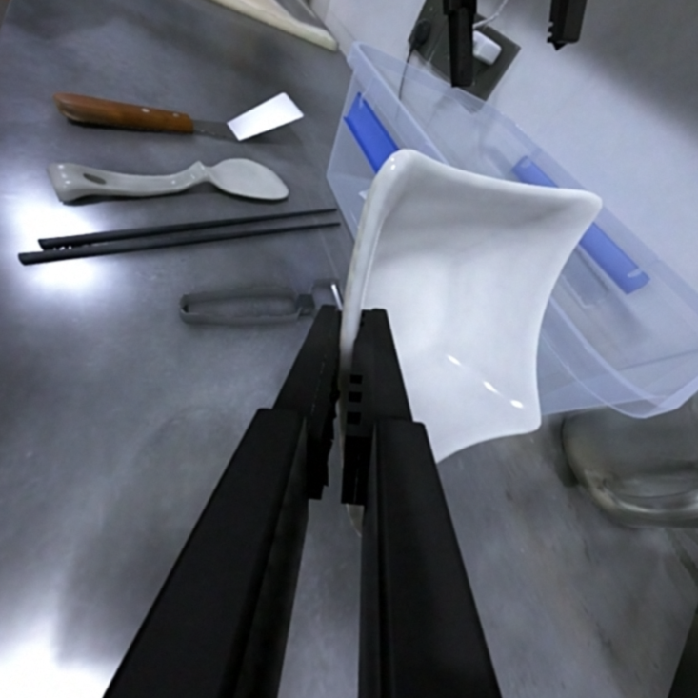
depth at the white rice paddle at pixel (237, 176): 0.28 m
nearest to cam (pixel (550, 484)|the black chopstick at pixel (94, 249)): the black chopstick at pixel (94, 249)
the black chopstick at pixel (94, 249) / the grey peeler at pixel (309, 306) distance: 0.16 m
depth reading for the spatula at pixel (97, 111): 0.23 m
farther object (the grey peeler at pixel (309, 306) | pixel (69, 371)): the grey peeler at pixel (309, 306)
